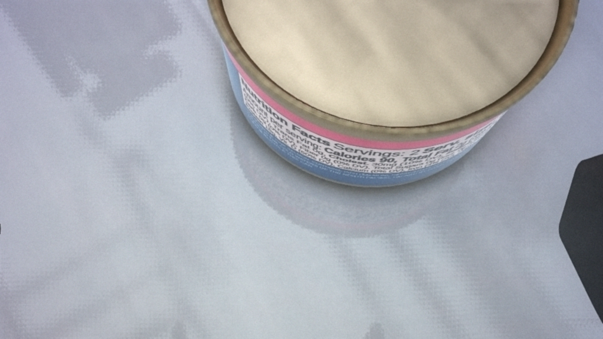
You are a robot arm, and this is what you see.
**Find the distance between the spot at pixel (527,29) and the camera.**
about 146 millimeters

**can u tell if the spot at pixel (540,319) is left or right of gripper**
right

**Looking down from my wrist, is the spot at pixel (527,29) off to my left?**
no

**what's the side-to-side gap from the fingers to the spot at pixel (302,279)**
right 3 millimeters

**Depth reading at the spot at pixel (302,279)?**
about 168 millimeters

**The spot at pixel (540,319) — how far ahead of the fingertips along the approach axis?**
about 47 millimeters

